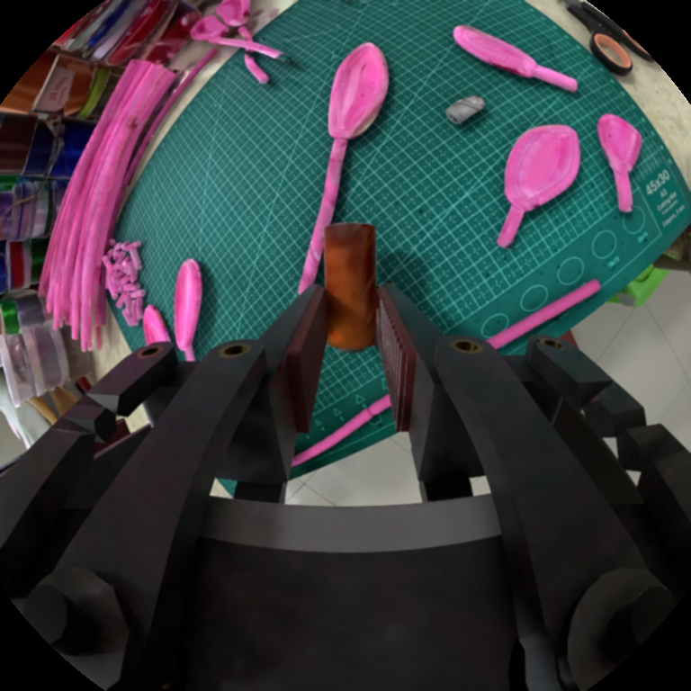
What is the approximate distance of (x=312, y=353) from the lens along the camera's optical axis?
7.8 centimetres

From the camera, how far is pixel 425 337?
6.4 cm

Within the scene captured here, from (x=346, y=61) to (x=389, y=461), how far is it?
1.119m

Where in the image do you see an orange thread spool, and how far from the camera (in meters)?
[346,302], 0.115 meters

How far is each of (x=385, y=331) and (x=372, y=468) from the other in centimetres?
110.0

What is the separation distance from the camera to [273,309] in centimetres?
17.5

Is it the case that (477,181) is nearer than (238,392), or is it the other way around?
(238,392)

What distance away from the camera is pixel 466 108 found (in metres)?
0.101

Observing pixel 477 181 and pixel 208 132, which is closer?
pixel 477 181

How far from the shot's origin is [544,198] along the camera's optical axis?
0.339 feet

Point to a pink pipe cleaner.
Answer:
(204, 61)

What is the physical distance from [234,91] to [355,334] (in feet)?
0.655

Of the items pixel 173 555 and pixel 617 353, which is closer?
pixel 173 555

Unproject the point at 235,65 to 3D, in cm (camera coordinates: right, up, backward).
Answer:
(-8.4, 21.2, -13.5)

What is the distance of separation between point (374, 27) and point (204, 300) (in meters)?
0.226

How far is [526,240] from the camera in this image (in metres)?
0.120

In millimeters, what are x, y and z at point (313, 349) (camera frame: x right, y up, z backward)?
(-9, -1, -80)

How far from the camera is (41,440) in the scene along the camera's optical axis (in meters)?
0.022

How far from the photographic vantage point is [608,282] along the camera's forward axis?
0.108 m
